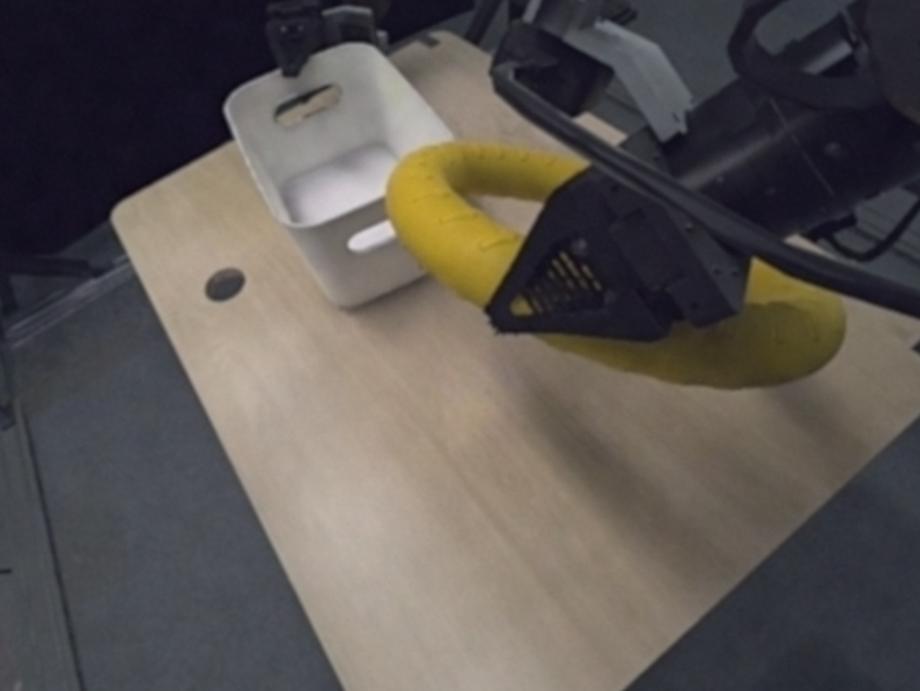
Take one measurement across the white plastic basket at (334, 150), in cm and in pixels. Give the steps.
Real size ≈ 19.2 cm
Edge pixels: (271, 211), (444, 125)
Apparent size = sqrt((444 - 271)^2 + (211 - 125)^2) = 193 px
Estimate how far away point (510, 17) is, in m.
1.79
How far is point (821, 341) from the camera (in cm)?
25.0
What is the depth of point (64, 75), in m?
1.42
